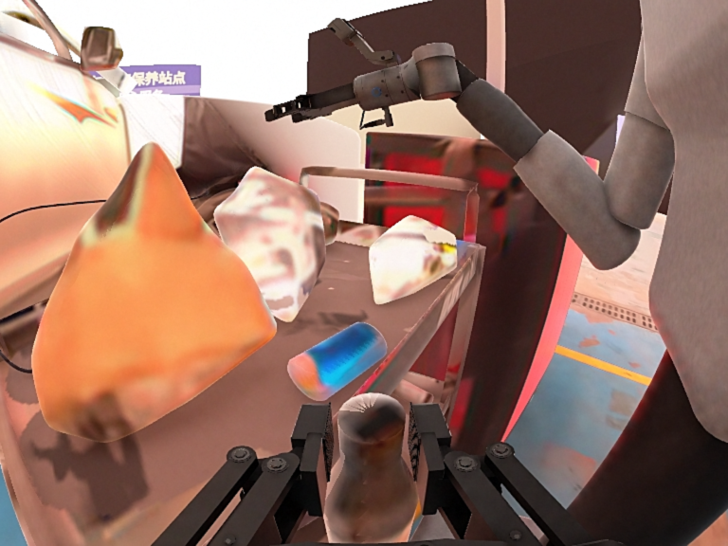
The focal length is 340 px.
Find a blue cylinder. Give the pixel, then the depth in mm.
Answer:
(307, 372), 243 mm

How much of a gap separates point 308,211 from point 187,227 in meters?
0.173

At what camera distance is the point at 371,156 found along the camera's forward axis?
0.725m

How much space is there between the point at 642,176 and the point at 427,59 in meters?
0.309

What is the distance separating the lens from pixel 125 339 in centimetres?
18.1

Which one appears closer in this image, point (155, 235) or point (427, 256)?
point (155, 235)

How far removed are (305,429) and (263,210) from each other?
0.994ft

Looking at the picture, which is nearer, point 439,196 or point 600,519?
point 600,519

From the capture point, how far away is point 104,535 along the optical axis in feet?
0.387

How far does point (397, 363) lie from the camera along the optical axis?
0.274 meters

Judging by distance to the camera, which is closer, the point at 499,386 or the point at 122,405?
the point at 122,405

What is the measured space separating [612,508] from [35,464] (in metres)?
0.450

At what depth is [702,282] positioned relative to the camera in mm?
114

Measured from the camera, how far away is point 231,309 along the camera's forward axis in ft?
0.759

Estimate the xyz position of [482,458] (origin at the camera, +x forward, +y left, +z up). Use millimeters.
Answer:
(72, -30, -46)

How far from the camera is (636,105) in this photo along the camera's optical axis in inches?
10.27

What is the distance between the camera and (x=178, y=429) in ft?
0.710

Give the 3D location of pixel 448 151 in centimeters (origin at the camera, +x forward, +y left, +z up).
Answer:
(60.2, -16.2, 23.3)
